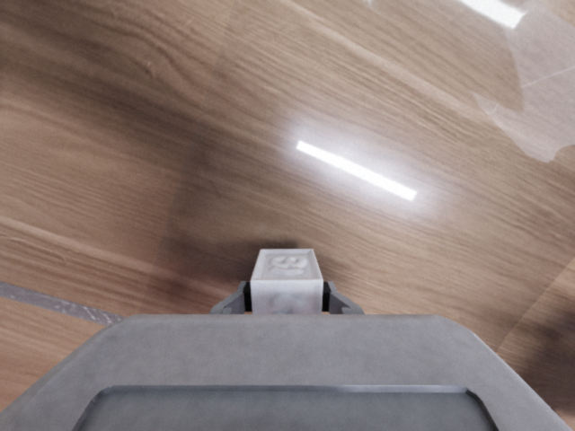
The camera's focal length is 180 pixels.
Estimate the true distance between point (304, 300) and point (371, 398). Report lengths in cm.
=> 6.5 centimetres
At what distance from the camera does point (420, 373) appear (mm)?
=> 74 millimetres
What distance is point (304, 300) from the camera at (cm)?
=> 12.9 centimetres
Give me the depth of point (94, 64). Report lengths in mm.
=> 154 millimetres
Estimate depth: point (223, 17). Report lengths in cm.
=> 14.8 centimetres
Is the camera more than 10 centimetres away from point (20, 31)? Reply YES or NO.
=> YES
